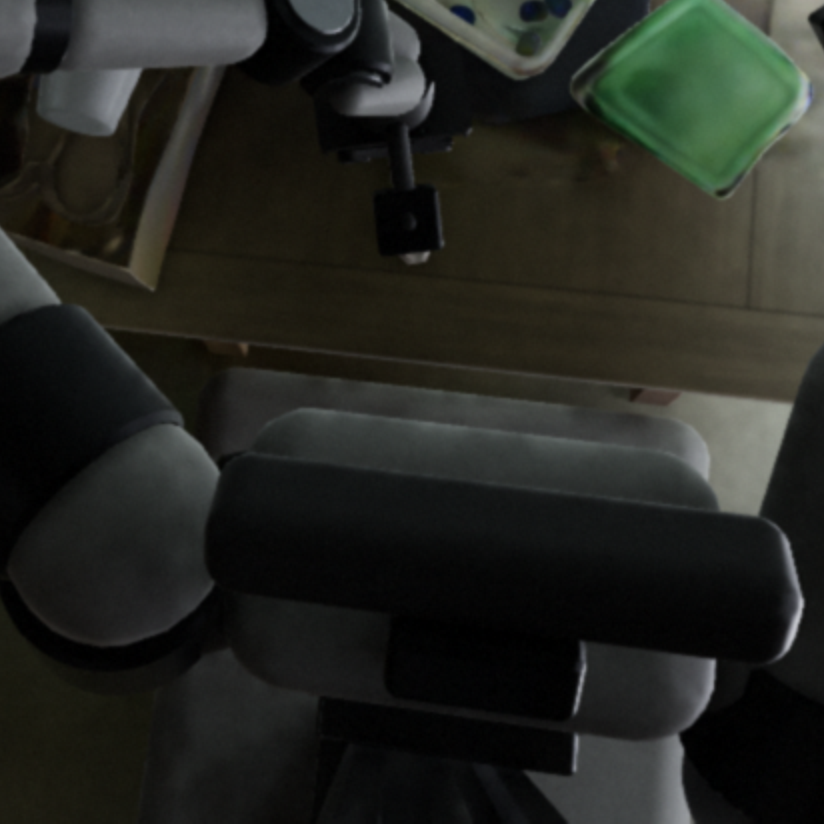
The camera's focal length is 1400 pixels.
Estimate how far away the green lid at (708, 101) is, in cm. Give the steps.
True size ≈ 13.1 cm
Opposite edges: (628, 30), (764, 151)
Size in pixels = √((764 - 628)² + (151 - 30)²) = 182 px
Depth = focal length · true size / size in pixels = 1400 · 13.1 / 182 = 100.8 cm
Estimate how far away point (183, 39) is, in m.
0.73
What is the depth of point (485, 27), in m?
1.12
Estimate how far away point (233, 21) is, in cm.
74.4
